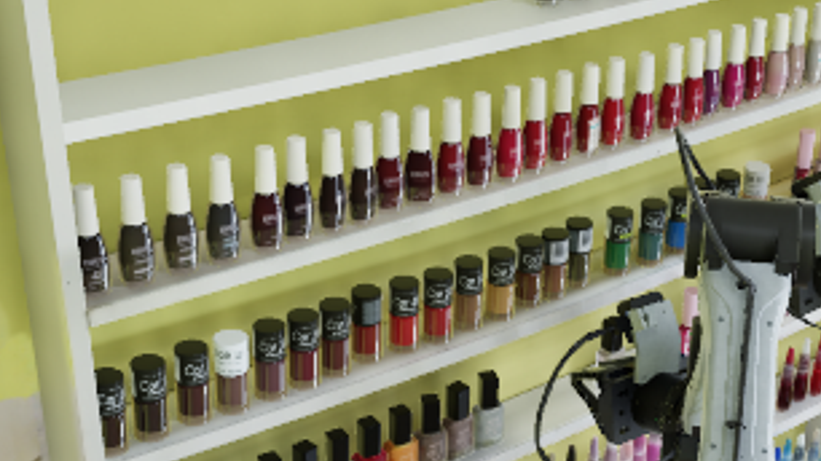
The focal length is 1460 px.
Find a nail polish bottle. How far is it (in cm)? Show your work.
Pixel: (755, 57)
Edge pixels: (753, 104), (758, 19)
Apparent span = √((758 - 753)² + (104 - 19)²) = 85 px
Physical span ≈ 8.5 cm
Depth = focal length · physical span / apparent span = 1460 · 8.5 / 85 = 146.0 cm
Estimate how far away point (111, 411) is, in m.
1.12
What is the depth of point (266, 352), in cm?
120.7
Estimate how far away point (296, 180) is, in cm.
114.8
